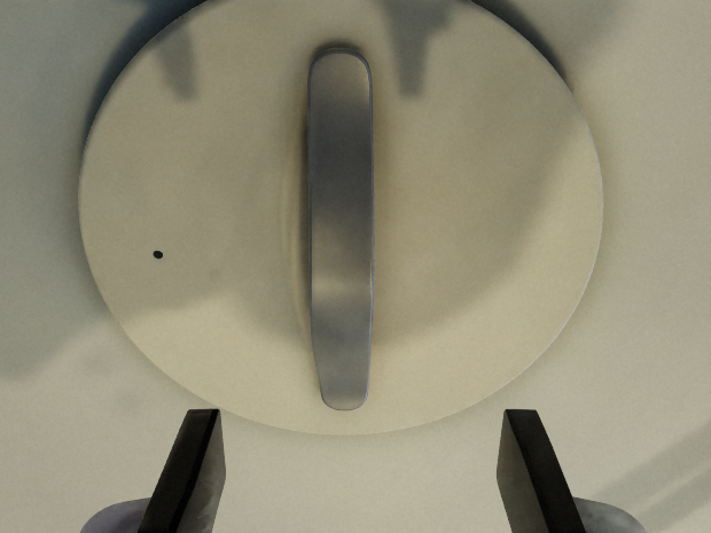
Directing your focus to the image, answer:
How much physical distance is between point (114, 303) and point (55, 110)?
0.257 feet

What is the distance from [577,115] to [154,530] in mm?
185

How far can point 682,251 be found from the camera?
0.27 metres

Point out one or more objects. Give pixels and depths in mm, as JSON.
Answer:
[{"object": "cream disc", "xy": [377, 236], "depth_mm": 244}]

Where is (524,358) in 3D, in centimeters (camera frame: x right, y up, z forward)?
(7.4, -4.0, 27.9)

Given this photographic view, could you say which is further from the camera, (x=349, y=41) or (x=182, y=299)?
(x=182, y=299)

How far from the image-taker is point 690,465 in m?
0.34

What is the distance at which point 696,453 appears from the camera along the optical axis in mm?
336

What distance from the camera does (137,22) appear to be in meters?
0.22

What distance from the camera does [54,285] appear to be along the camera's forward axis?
275mm

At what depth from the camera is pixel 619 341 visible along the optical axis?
0.971 feet

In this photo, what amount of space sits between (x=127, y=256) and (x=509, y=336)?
0.525 feet

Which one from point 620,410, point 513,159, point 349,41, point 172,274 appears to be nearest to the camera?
point 349,41

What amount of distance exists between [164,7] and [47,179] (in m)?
0.08

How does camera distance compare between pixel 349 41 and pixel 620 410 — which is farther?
pixel 620 410

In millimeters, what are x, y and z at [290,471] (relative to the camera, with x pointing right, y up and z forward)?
(-34, -109, 339)

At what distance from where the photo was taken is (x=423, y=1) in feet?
0.66

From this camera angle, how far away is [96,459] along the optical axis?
33.1 centimetres
